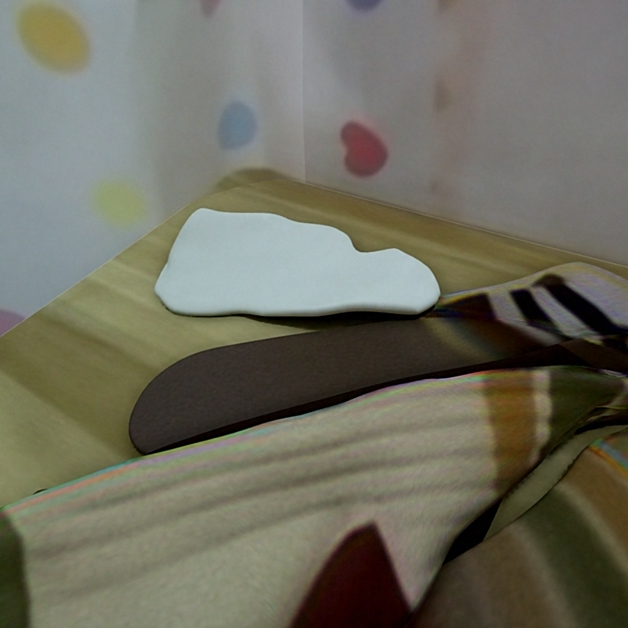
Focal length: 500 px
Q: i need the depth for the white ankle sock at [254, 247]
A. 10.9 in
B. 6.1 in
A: A
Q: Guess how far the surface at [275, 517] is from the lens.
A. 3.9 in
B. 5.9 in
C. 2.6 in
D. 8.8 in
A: B
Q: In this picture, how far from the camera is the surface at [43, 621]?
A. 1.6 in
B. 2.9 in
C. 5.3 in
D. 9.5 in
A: C
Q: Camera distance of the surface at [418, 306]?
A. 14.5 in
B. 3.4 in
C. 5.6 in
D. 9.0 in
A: D
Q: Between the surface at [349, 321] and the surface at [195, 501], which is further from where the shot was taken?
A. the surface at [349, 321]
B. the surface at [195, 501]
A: A
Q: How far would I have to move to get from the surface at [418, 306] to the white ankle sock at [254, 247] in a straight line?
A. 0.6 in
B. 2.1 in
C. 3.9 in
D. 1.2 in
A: C
